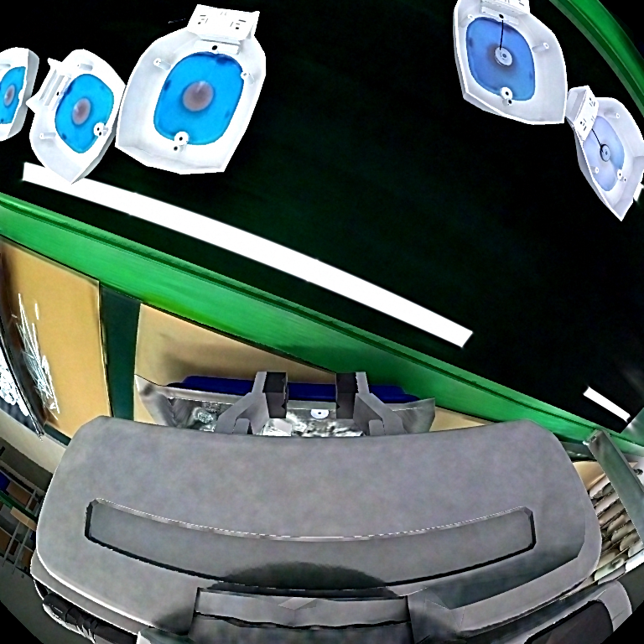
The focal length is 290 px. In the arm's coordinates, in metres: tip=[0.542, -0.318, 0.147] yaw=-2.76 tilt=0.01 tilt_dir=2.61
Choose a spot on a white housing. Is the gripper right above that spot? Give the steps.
White housing: pixel (504, 70)
Spot straight below the gripper: (314, 304)
Error right in the image ≈ 0.131 m
Error up in the image ≈ 0.191 m
Image right, in the arm's axes = (cos(yaw), sin(yaw)) = (cos(-2.76), sin(-2.76)) = (-0.928, -0.372)
Image up, in the arm's axes = (-sin(yaw), cos(yaw)) = (0.372, -0.928)
Move = error right × image right + error up × image up = 0.131 × (-0.928, -0.372) + 0.191 × (0.372, -0.928) = (-0.051, -0.226) m
Target = tip + move = (0.542, -0.318) + (-0.051, -0.226) = (0.491, -0.544) m
Distance to move = √((-0.051)² + (-0.226)²) = 0.232 m
Lined up (within 0.02 m)? 0.232 ≥ 0.02, so no
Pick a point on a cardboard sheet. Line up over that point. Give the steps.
Cardboard sheet: pixel (76, 333)
Spot straight below the gripper: (314, 304)
Error right in the image ≈ -0.240 m
Error up in the image ≈ -0.022 m
Image right, in the arm's axes = (cos(yaw), sin(yaw)) = (cos(-2.76), sin(-2.76)) = (-0.928, -0.372)
Image up, in the arm's axes = (-sin(yaw), cos(yaw)) = (0.372, -0.928)
Move = error right × image right + error up × image up = -0.240 × (-0.928, -0.372) + (-0.022) × (0.372, -0.928) = (0.215, 0.110) m
Target = tip + move = (0.542, -0.318) + (0.215, 0.110) = (0.757, -0.208) m
Distance to move = √(0.215² + 0.110²) = 0.242 m
Lined up already (within 0.02 m)? 0.242 ≥ 0.02, so no
